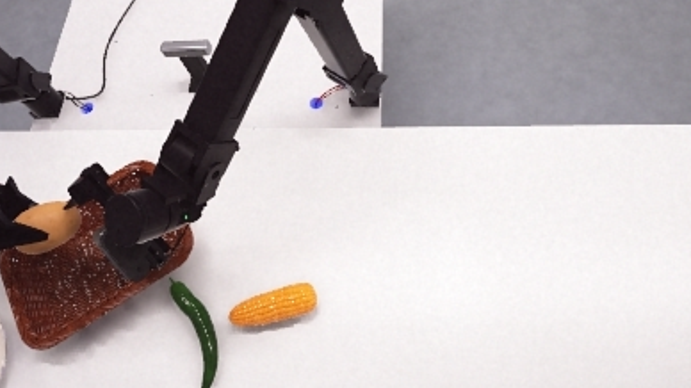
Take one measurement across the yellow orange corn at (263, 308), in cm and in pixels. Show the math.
True span ≈ 13.7 cm
Edges: (228, 317), (316, 295)
Span in the image = √((316 − 228)² + (317 − 295)²) = 91 px
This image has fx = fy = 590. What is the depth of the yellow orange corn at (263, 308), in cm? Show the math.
Depth = focal length × true span / span in the image = 590 × 13.7 / 91 = 88.8 cm
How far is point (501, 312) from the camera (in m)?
0.859
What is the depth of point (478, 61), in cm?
194.6
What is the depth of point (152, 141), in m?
1.078
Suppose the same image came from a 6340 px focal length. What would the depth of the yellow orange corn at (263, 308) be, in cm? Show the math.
Depth = focal length × true span / span in the image = 6340 × 13.7 / 91 = 954.5 cm
